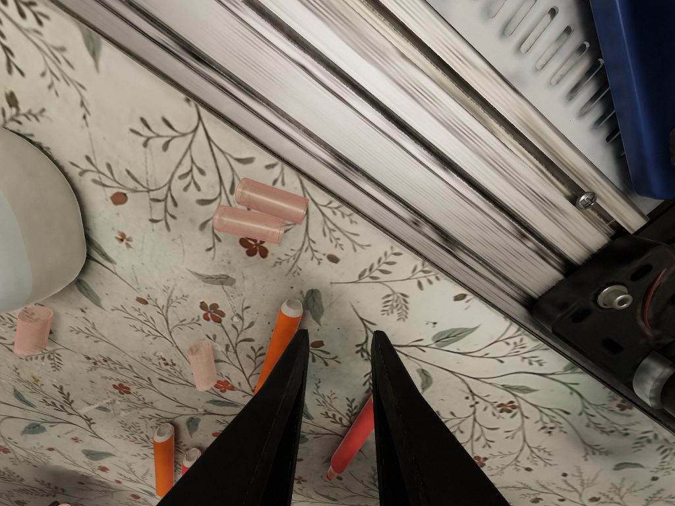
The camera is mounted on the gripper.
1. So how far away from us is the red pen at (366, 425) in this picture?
0.185 metres.
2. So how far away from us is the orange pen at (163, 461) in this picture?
0.212 metres.
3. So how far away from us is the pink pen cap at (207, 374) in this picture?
0.171 metres.
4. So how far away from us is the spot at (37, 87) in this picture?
0.116 metres.
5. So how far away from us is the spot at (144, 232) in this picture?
0.144 metres.
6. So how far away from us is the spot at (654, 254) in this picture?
0.121 metres.
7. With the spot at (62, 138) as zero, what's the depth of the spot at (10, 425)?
0.098 metres.
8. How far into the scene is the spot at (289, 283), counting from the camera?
0.155 metres.
